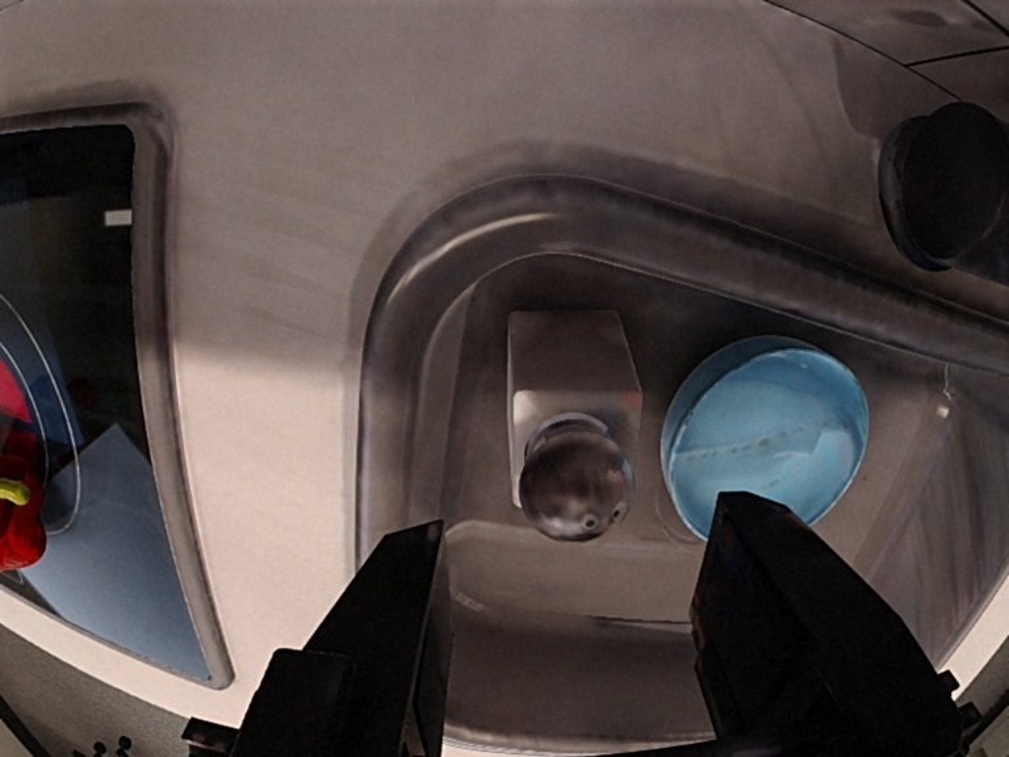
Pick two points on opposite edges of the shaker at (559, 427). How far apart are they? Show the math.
Physical size ~ 3.1 cm
Opposite edges: (508, 427), (639, 427)
Apparent size = 639 - 508 = 131 px
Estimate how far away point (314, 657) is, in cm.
4.5
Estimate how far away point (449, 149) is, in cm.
9.7
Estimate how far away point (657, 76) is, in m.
0.090
